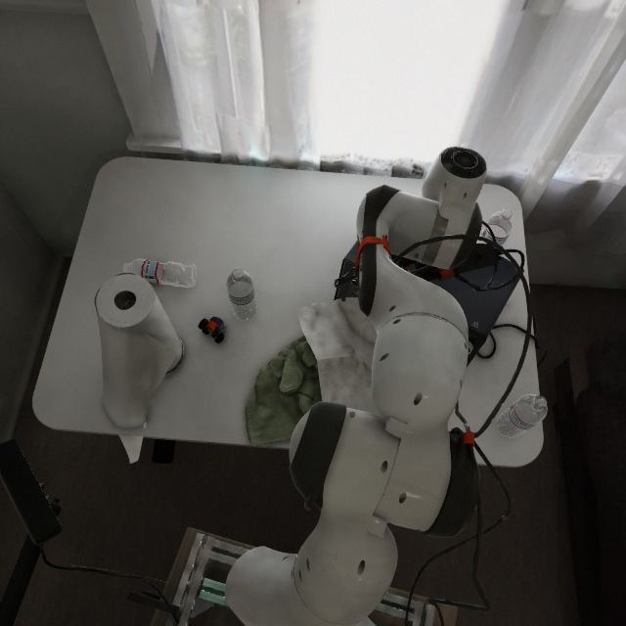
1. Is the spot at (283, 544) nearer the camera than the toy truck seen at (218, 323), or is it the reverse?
The toy truck seen at (218, 323)
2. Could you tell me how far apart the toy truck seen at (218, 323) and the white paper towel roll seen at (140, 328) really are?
26 centimetres
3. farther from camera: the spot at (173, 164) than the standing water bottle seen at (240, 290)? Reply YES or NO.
YES
